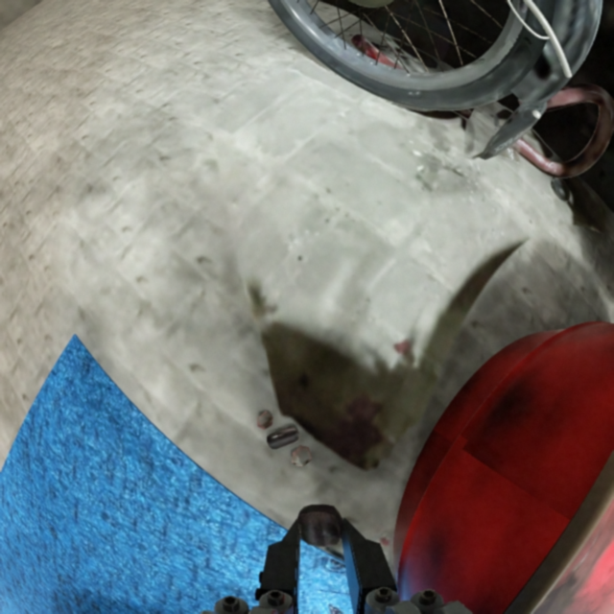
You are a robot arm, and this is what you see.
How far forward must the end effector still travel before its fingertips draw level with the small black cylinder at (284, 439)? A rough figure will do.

23cm

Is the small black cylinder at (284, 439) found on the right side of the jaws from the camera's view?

No

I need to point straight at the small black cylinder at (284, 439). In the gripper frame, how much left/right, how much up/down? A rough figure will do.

Left by 3cm and down by 3cm

